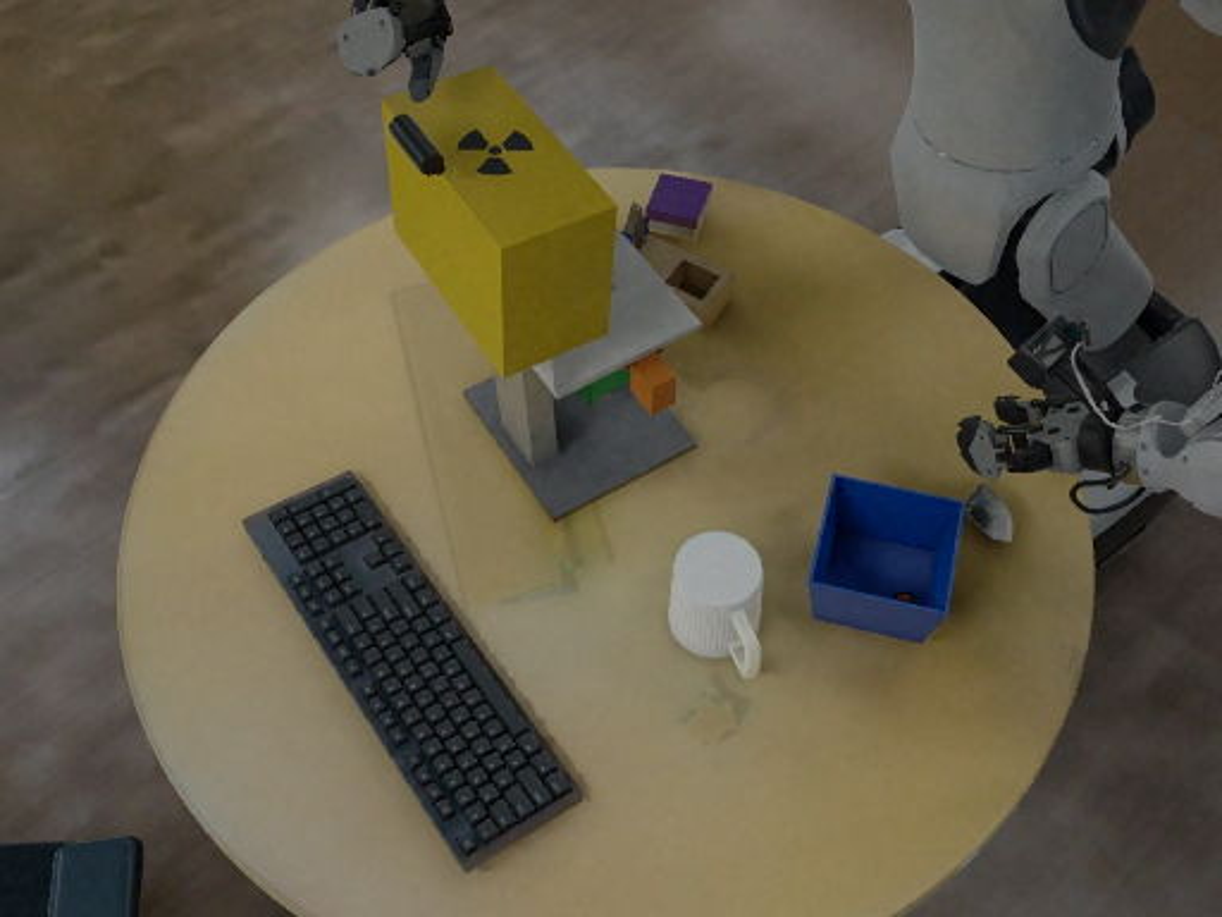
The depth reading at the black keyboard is 1.3 m.
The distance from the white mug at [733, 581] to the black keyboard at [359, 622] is 0.4 m.
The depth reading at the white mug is 1.2 m.
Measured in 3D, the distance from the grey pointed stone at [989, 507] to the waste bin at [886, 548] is 0.1 m.
